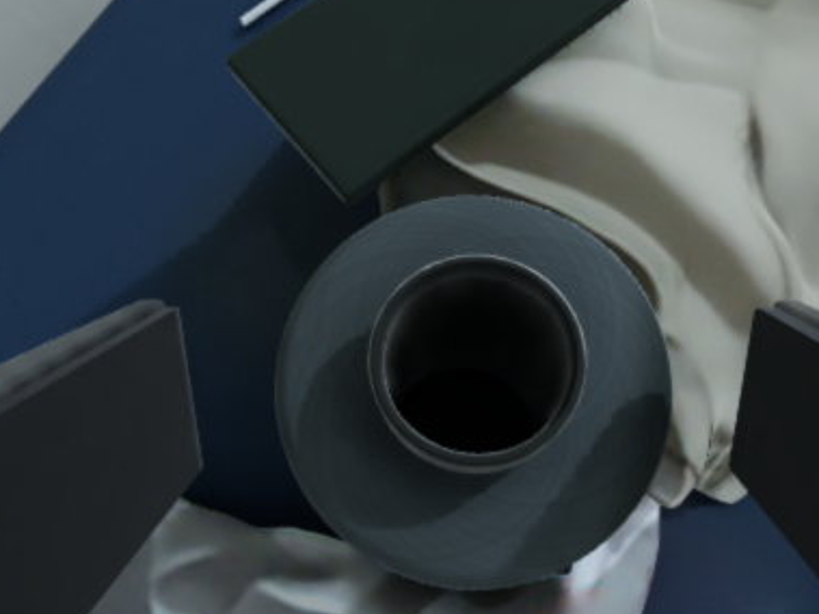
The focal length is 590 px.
With 0.2 metres more along my pointing direction, would I still be short of the dark green flat block @ [342, 52]? (yes/no)
Answer: No
is the dark green flat block @ [342, 52] on the gripper's right side
(yes/no)
Answer: No
Where is the dark green flat block @ [342, 52] vertically relative to where my hand is pointing, in the wrist camera image?
Answer: Up by 0.063 metres
